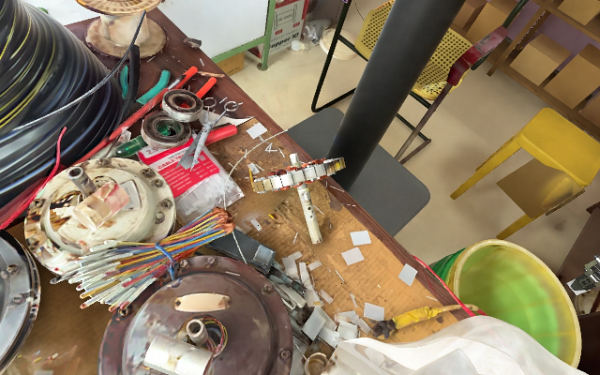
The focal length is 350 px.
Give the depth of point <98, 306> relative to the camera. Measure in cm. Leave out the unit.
40.7
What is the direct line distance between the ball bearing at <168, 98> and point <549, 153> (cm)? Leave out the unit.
133.6
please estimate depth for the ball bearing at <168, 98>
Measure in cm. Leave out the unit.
55.4
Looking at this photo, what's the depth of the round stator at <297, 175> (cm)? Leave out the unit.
42.9
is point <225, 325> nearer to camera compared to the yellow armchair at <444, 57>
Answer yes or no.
Yes.
